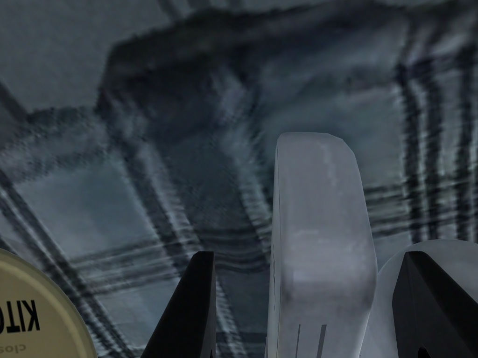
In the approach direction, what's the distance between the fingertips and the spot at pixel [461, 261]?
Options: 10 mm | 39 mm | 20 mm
20 mm
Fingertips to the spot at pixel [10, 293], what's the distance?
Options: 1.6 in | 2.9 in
2.9 in
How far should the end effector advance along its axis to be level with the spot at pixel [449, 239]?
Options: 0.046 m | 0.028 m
0.028 m
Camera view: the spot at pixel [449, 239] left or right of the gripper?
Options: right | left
right
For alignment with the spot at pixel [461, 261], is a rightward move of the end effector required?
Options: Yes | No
Yes
